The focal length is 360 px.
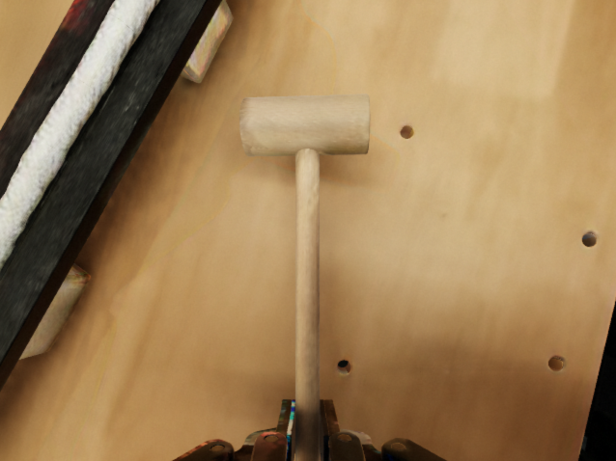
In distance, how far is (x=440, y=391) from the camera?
229 mm

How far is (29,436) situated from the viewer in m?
0.25

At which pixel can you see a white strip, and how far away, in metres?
(35,175), 0.185 metres

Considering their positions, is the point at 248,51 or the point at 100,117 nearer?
the point at 100,117

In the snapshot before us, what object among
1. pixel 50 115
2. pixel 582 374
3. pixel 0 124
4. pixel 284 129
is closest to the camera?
pixel 284 129

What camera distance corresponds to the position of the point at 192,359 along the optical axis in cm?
24.2

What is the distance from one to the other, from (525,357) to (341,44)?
237mm

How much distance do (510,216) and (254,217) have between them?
0.17 meters

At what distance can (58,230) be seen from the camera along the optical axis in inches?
7.64

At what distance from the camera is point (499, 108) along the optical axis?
0.774 feet

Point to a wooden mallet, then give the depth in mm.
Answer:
[314,120], 162 mm

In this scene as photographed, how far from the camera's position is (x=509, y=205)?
0.761 feet

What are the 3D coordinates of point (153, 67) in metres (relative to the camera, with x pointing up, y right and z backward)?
(0.088, -0.083, -0.194)

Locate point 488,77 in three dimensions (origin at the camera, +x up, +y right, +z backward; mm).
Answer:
(101, 119, -238)

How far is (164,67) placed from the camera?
7.62 inches

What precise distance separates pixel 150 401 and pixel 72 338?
2.75 inches

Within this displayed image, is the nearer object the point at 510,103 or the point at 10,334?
the point at 10,334

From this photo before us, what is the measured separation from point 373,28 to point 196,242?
0.19m

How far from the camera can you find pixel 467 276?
0.23 metres
